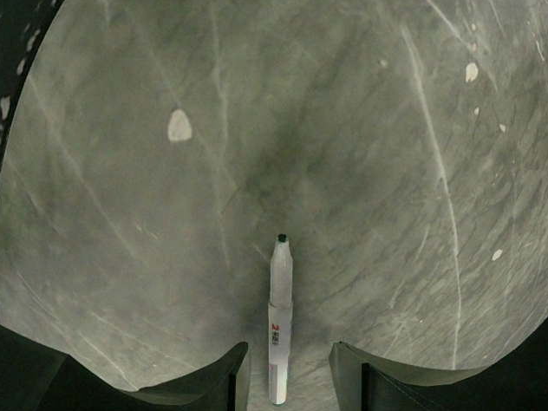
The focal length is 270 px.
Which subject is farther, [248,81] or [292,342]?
[292,342]

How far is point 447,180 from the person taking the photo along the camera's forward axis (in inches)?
3.58

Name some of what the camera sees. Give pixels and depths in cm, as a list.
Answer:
- white pen (278, 305): 10.2 cm

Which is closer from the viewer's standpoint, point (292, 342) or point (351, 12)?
point (351, 12)

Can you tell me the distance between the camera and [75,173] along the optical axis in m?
0.087

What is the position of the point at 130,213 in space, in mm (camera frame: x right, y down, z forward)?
(-56, 3, 94)

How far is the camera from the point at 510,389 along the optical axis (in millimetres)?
20

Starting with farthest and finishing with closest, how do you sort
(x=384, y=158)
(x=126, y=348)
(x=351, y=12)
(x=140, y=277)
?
(x=126, y=348) > (x=140, y=277) > (x=384, y=158) > (x=351, y=12)

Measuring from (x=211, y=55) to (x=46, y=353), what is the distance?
8.3 cm

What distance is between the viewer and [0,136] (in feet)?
0.245

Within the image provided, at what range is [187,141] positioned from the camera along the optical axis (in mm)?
84

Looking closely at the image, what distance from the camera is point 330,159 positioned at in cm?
8.7

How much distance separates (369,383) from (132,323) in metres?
0.119

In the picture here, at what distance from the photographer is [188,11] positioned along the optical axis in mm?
66

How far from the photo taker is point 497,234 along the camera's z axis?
0.103 metres

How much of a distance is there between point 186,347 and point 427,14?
18.5 cm

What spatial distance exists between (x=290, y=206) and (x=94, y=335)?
14.7cm

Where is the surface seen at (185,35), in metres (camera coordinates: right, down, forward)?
(-0.027, -0.053, 0.070)
